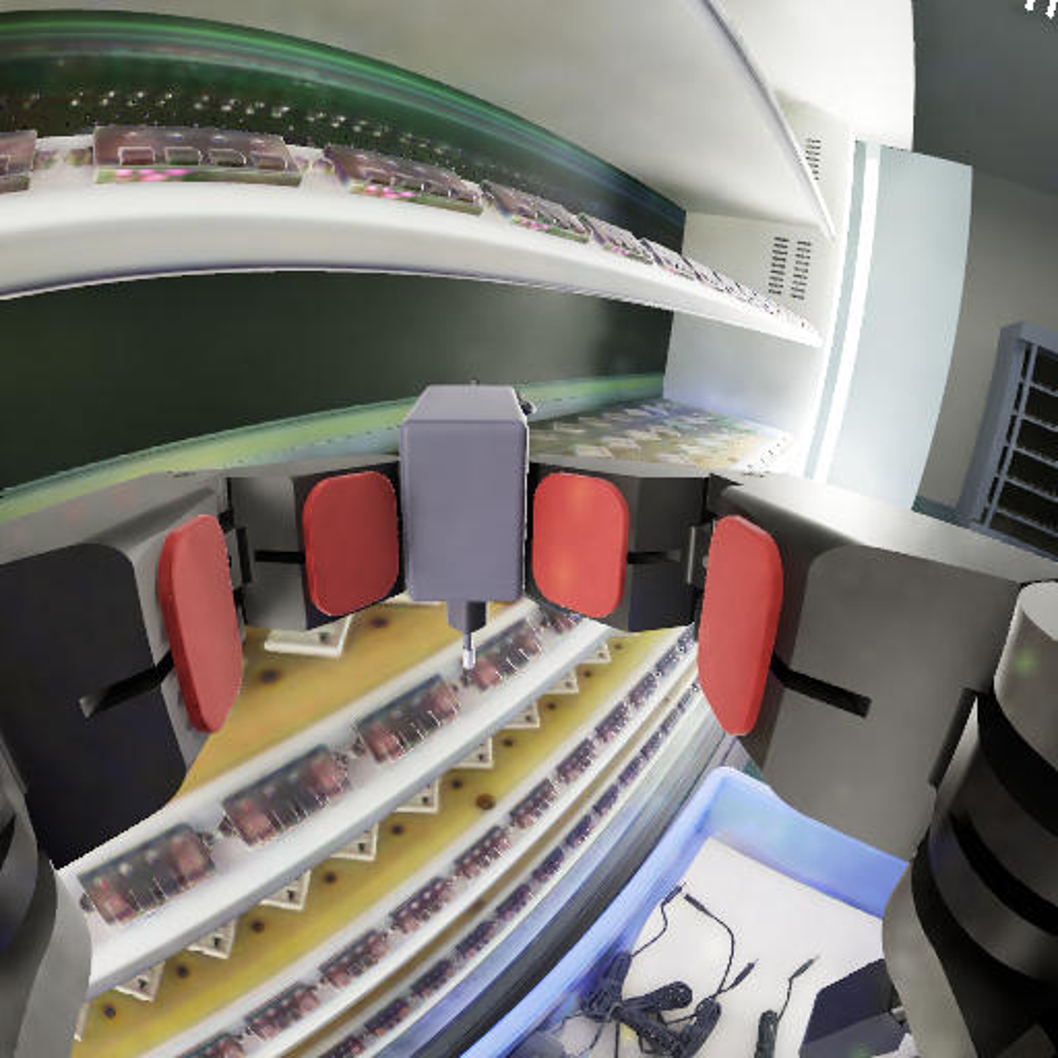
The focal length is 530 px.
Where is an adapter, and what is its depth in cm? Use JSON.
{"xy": [482, 511], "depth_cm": 13.5}
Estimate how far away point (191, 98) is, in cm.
26.2
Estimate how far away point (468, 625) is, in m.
0.162
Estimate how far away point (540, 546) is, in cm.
13.8
